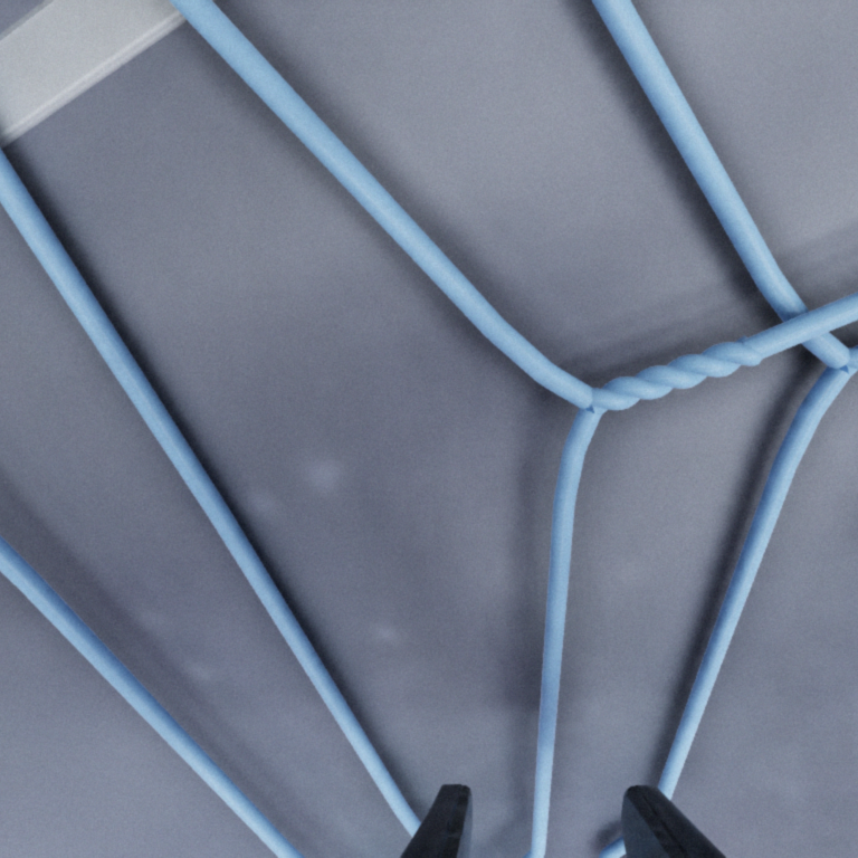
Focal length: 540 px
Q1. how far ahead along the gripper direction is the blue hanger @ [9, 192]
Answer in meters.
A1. 0.022 m.

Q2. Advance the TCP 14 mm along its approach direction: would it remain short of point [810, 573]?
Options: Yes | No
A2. Yes

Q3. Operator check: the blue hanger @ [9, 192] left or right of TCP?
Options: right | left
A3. left

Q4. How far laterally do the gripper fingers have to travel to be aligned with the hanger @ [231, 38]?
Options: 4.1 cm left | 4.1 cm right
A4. 4.1 cm left

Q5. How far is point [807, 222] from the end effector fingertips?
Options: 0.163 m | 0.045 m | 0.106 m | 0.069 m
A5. 0.106 m

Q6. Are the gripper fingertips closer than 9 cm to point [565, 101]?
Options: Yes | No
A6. No

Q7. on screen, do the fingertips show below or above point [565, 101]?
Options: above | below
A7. below

